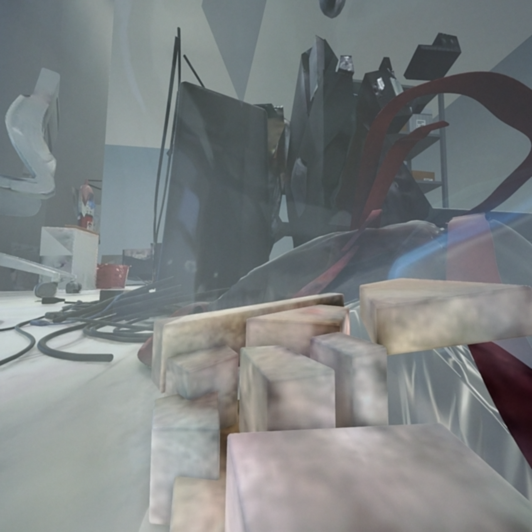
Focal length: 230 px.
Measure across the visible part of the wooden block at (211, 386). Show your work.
True size ≈ 3.1 cm
Edge pixels: (165, 386), (238, 387)
Apparent size = sqrt((238 - 165)^2 + (387 - 386)^2) = 73 px
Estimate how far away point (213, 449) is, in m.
0.067
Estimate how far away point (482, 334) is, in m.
0.067
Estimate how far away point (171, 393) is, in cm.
9.3
